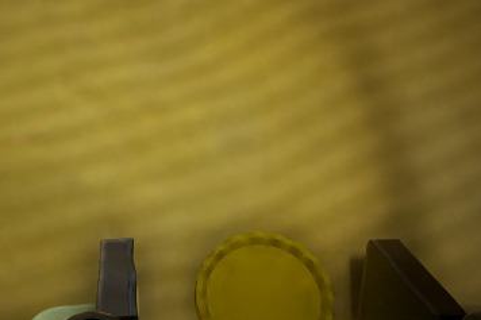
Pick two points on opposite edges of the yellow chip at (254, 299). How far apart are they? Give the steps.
Real size ≈ 3.2 cm
Edges: (194, 299), (333, 299)
Size in pixels = 333 − 194 = 139 px
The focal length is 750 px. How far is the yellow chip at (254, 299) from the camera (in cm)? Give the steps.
Depth = focal length × real size / size in pixels = 750 × 3.2 / 139 = 17.3 cm
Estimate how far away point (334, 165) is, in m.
0.18
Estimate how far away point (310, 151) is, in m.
0.19
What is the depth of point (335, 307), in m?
0.17
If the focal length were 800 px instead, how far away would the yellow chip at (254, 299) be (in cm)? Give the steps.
Depth = focal length × real size / size in pixels = 800 × 3.2 / 139 = 18.4 cm
